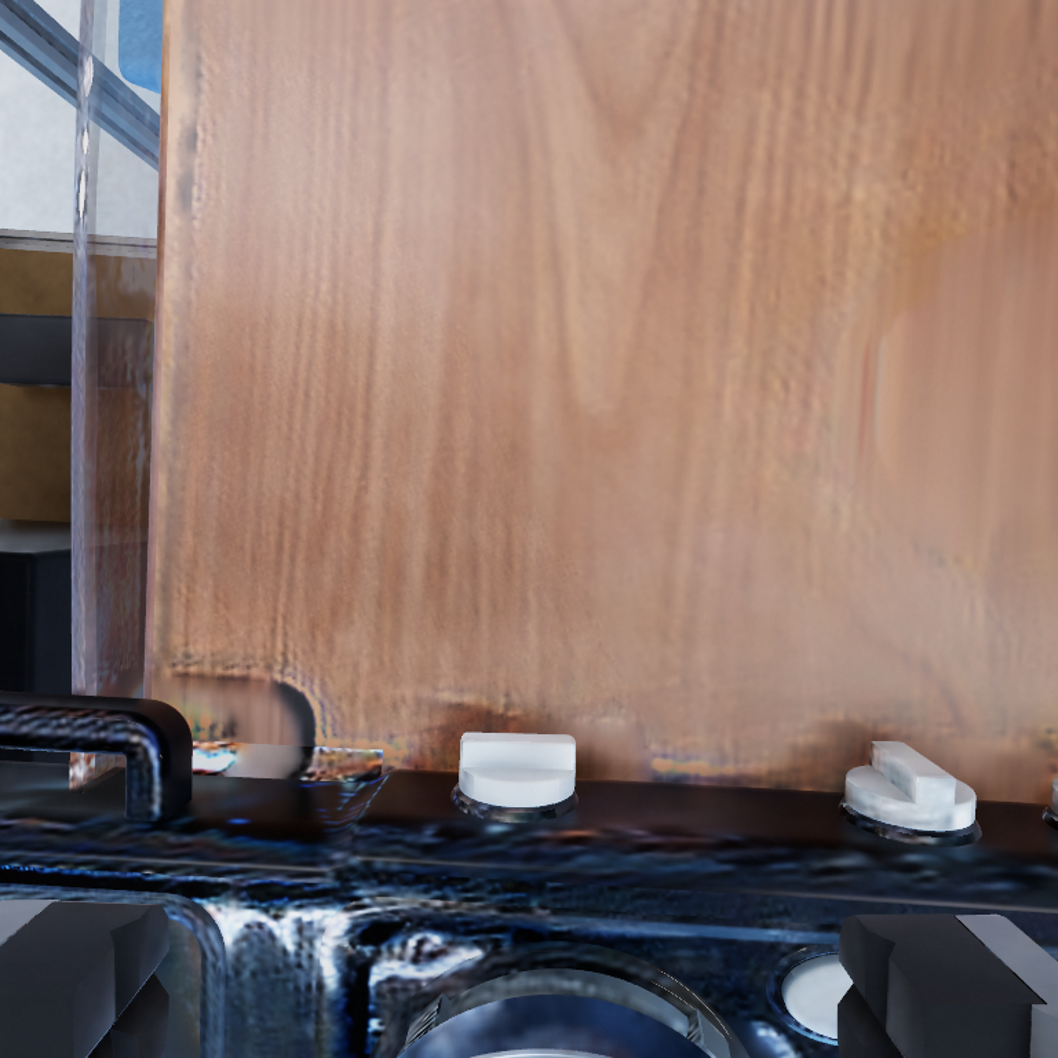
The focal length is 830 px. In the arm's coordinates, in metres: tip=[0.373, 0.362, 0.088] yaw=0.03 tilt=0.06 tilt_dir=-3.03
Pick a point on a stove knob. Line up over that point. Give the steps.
Stove knob: at (909, 791)
Spot straight below the gripper: (548, 679)
Error right in the picture ≈ 0.082 m
Error up in the picture ≈ -0.017 m
Picture right, in the arm's axes = (cos(yaw), sin(yaw)) = (cos(0.03), sin(0.03)) = (1.000, 0.030)
Picture up, in the arm's axes = (-sin(yaw), cos(yaw)) = (-0.030, 1.000)
Move = error right · picture right + error up · picture up = 0.082 · (1.000, 0.030) + (-0.017) · (-0.030, 1.000) = (0.083, -0.015) m
Goal = tip + move = (0.373, 0.362) + (0.083, -0.015) = (0.456, 0.347) m
Length of the move = √(0.083² + (-0.015)²) = 0.084 m
Lined up before moving (within 0.02 m)? 0.084 ≥ 0.02, so no
